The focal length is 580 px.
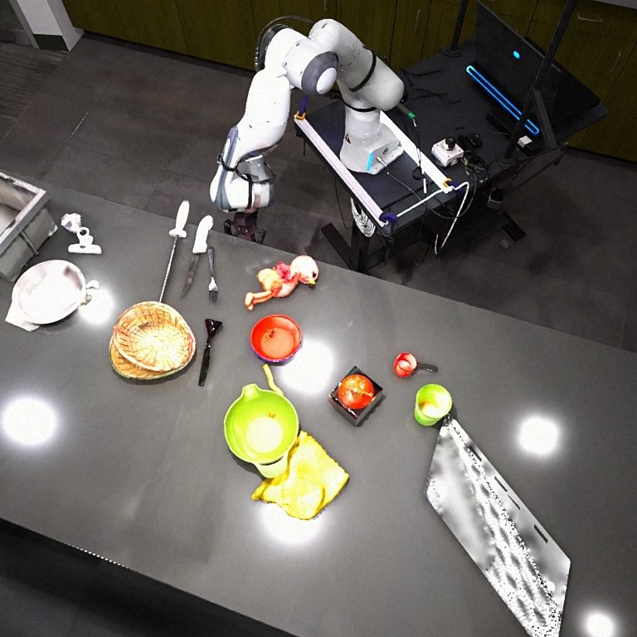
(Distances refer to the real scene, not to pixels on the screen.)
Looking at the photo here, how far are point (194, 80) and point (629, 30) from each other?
226.1 centimetres

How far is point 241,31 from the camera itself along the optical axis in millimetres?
3093

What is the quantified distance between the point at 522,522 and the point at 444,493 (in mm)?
192

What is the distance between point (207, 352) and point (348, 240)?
1440 millimetres

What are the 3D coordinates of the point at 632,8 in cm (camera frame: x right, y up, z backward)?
(127.6, 125.9, -234.5)

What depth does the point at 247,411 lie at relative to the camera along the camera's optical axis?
5.005 feet

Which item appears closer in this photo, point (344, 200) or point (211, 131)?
point (344, 200)

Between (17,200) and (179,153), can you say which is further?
(179,153)

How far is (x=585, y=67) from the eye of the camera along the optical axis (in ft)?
8.62

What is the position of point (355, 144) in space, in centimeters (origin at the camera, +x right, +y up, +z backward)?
(12.0, 56.6, -187.9)

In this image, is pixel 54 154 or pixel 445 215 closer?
pixel 445 215

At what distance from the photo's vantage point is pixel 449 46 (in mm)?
2281

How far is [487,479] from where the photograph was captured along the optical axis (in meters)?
1.44

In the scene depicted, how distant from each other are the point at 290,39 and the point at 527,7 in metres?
1.59

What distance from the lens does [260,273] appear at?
5.522 feet

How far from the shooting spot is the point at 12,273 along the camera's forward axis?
1717 mm

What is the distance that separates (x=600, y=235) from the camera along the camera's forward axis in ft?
9.45

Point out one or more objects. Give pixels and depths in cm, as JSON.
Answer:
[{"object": "yellow cloth", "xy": [299, 489], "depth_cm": 143.8}, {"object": "black box", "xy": [365, 389], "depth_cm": 145.4}, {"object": "green cup", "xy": [431, 398], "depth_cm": 152.8}, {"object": "green colander bowl", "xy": [281, 431], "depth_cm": 152.1}]
